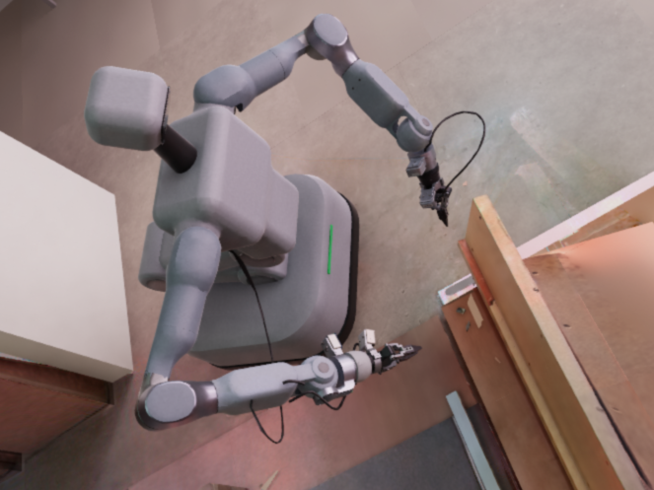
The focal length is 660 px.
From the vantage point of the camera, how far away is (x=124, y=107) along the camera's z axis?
1.304 m

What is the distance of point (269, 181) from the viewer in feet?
5.507

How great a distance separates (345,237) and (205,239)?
68.7 centimetres

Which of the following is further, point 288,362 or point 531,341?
point 288,362

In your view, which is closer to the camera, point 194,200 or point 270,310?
point 194,200

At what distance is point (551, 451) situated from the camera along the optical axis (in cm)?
154.1

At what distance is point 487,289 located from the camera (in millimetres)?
1733

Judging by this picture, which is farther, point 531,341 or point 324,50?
point 324,50

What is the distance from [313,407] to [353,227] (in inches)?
22.68

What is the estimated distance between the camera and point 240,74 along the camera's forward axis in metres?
1.650

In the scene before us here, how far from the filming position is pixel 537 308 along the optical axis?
149.0 centimetres

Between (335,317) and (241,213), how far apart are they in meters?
0.550

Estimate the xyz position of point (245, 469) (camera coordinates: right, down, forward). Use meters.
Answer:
(-0.256, 0.703, 2.070)

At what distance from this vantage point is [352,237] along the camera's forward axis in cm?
209.6

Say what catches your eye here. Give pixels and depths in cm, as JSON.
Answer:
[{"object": "long thin strip", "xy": [479, 452], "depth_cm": 168.4}, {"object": "large wooden panel", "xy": [628, 424], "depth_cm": 133.2}, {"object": "long pale wooden strip", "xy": [540, 402], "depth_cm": 155.5}]

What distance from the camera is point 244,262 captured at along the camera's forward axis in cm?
183.8

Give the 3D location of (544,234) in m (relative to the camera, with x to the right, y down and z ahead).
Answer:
(0.597, -0.030, 1.814)

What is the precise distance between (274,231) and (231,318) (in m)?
0.437
